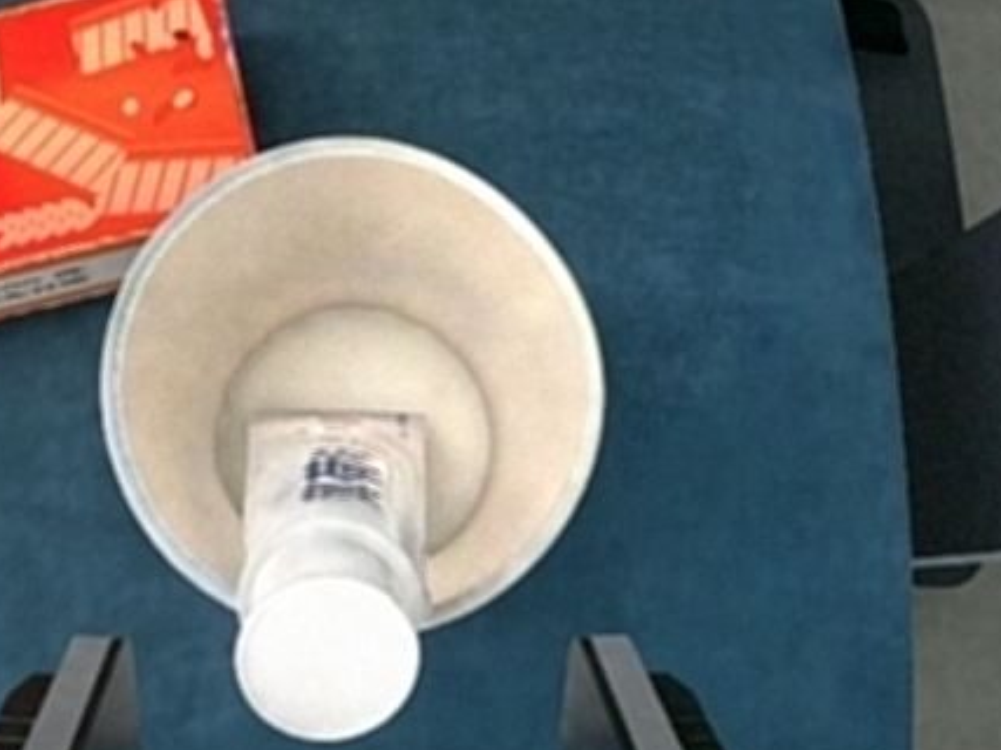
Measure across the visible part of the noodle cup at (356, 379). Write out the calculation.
Physical span ≈ 11.2 cm
Edge pixels: (103, 351), (604, 407)
Span in pixels = √((604 − 103)² + (407 − 351)²) = 504 px
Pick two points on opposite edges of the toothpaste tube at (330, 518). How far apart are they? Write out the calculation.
Physical span ≈ 4.0 cm
Edge pixels: (243, 515), (423, 522)
Span in pixels = √((423 − 243)² + (522 − 515)²) = 180 px
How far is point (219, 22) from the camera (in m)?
0.327
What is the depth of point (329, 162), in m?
0.261
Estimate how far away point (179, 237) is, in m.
0.257
